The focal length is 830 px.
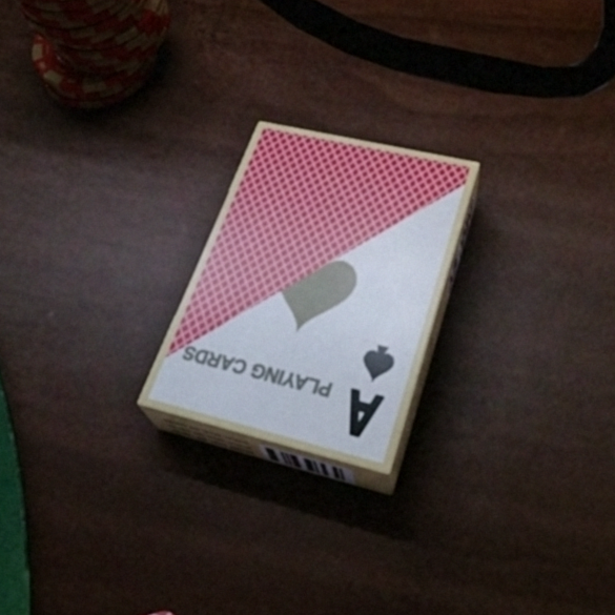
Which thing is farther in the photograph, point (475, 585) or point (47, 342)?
point (47, 342)

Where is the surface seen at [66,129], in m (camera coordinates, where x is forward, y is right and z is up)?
(0.276, -0.079, 0.058)

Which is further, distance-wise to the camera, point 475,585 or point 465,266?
point 465,266

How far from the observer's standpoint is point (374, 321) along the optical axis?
0.21 meters

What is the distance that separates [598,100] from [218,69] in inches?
4.84

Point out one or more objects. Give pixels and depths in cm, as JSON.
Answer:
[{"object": "red poker chip", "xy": [122, 12], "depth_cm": 25.3}, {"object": "card box", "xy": [252, 361], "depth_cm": 20.7}]

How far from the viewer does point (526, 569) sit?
0.19 m

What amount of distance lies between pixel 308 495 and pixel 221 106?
13.3 centimetres

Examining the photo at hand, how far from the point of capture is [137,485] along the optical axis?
0.21 meters

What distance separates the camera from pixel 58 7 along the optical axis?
24.3 cm

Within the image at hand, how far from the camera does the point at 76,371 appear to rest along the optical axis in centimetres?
23.3

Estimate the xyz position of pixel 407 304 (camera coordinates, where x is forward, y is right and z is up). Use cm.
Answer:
(20.9, 2.5, 0.1)

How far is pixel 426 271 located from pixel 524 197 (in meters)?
0.05

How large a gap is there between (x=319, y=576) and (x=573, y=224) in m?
0.12

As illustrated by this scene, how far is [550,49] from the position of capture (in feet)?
0.88

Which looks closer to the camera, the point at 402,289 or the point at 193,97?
the point at 402,289

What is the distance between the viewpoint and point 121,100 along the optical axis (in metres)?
0.28

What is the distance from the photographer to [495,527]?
0.655 ft
